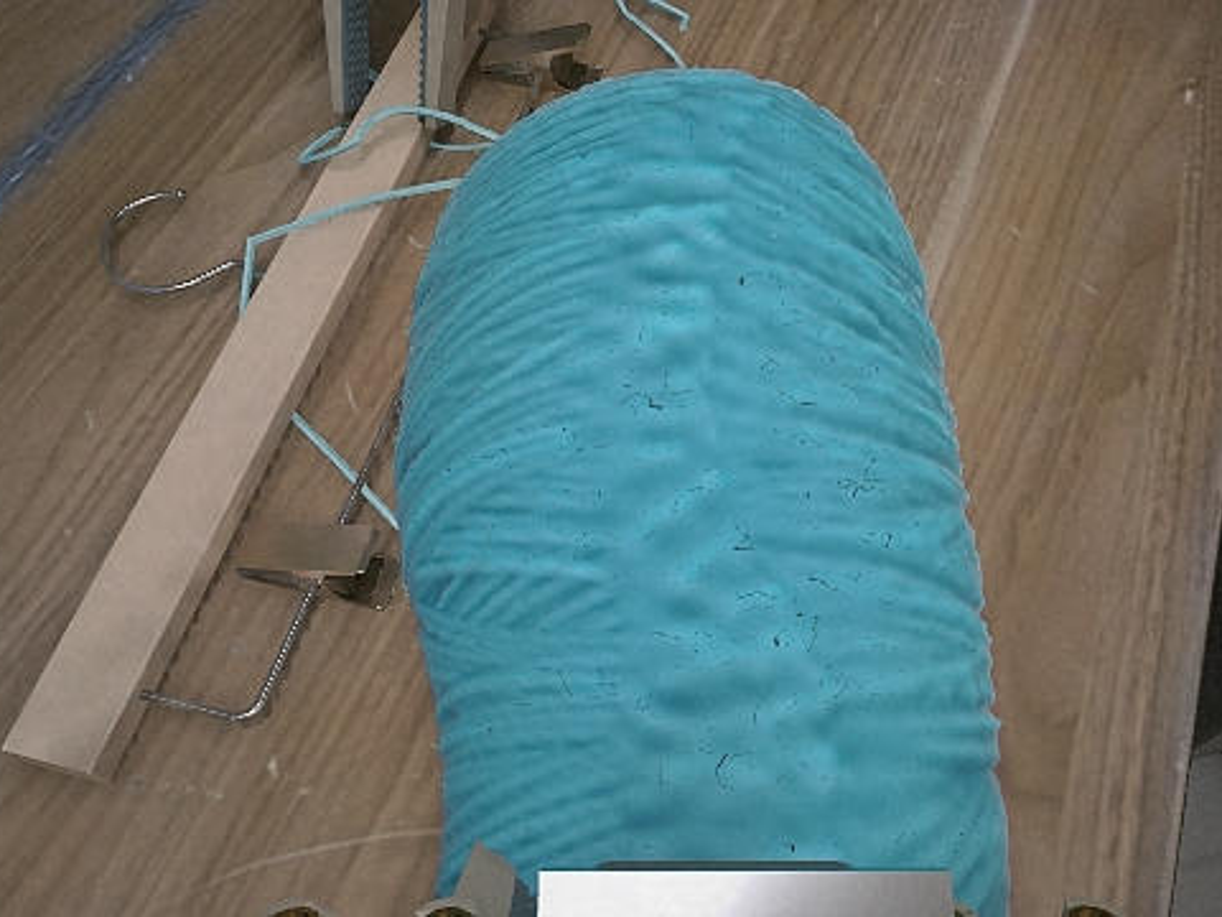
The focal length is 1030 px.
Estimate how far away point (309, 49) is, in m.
0.457
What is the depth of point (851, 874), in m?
0.068
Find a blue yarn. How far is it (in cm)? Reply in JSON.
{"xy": [619, 564], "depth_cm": 15.0}
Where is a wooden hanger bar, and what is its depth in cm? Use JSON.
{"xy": [120, 620], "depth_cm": 30.0}
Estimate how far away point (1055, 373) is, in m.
0.364
